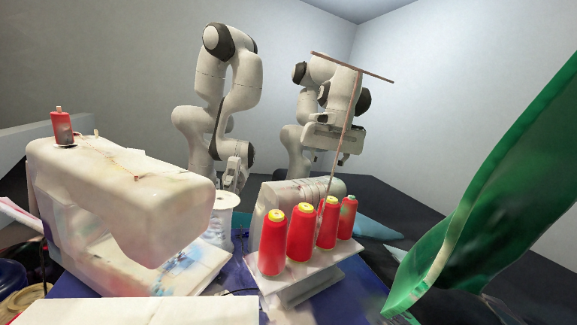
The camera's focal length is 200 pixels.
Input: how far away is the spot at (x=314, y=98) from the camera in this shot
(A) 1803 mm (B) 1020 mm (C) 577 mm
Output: (B)
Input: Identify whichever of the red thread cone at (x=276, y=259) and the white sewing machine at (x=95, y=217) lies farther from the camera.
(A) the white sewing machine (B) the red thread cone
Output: (A)
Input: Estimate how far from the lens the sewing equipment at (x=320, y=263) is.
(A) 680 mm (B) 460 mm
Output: (B)
